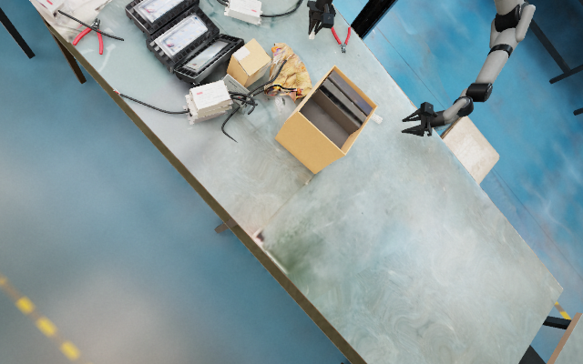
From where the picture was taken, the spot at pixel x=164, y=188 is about 6 feet away.
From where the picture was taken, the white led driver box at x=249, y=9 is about 4 feet away.
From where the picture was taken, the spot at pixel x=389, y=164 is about 4 feet away.
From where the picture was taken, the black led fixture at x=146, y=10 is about 3 feet away.
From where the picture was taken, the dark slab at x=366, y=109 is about 3 feet away.
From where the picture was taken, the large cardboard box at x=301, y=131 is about 3 feet away.
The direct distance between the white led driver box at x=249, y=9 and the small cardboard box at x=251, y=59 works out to 1 foot.
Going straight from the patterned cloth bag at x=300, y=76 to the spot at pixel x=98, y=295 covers 5 feet.
